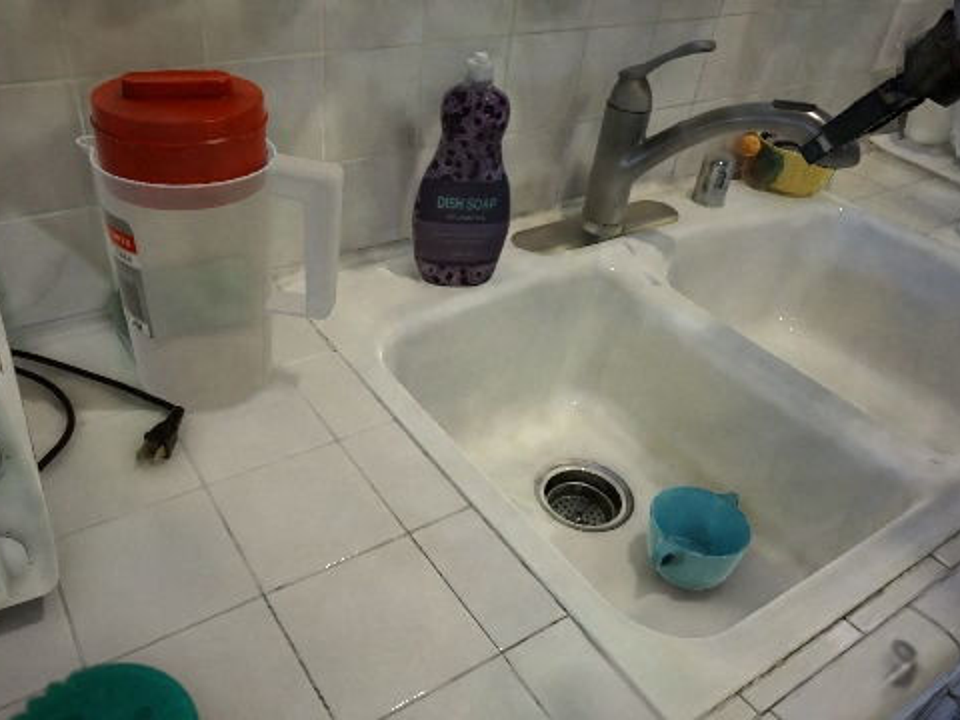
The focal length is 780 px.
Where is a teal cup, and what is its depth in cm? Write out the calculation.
Location: (695, 547)
Edges: (648, 538), (752, 538)
Span in pixels = 752 - 648 = 104 px
True span ≈ 10.1 cm
Distance from the camera = focal length * true span / span in pixels = 780 * 10.1 / 104 = 75.8 cm
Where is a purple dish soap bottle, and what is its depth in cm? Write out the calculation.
Location: (469, 159)
Edges: (462, 82), (462, 287)
Span in pixels = 287 - 82 = 205 px
True span ≈ 21.1 cm
Distance from the camera = focal length * true span / span in pixels = 780 * 21.1 / 205 = 80.3 cm
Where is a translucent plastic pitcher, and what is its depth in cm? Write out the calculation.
Location: (225, 257)
Edges: (116, 272), (337, 275)
Span in pixels = sqrt((337 - 116)^2 + (275 - 272)^2) = 221 px
True span ≈ 16.7 cm
Distance from the camera = focal length * true span / span in pixels = 780 * 16.7 / 221 = 58.9 cm
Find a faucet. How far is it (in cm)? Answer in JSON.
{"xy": [801, 123], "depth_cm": 79.4}
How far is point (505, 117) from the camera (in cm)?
74.4
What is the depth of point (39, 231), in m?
0.666
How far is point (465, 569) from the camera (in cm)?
54.5
